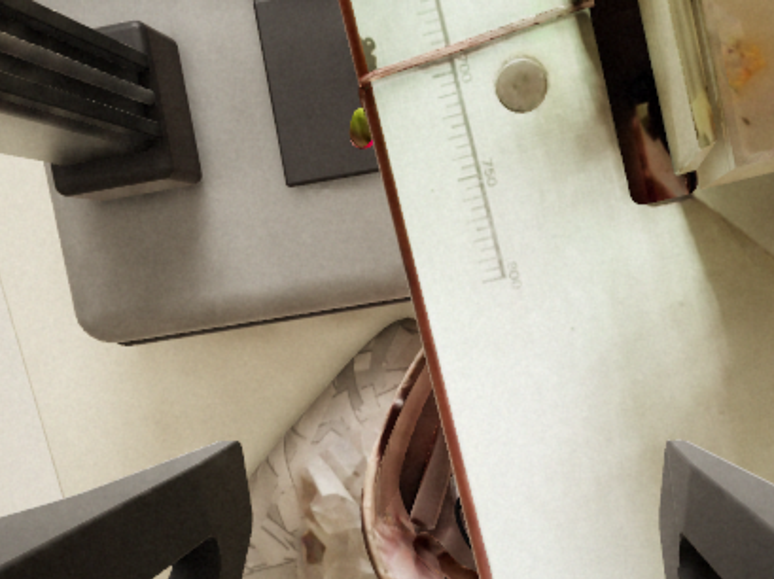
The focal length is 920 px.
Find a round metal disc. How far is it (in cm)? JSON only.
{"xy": [530, 86], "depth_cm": 44.0}
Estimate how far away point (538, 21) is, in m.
0.434
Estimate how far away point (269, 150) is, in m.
1.011
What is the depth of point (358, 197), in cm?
100.9
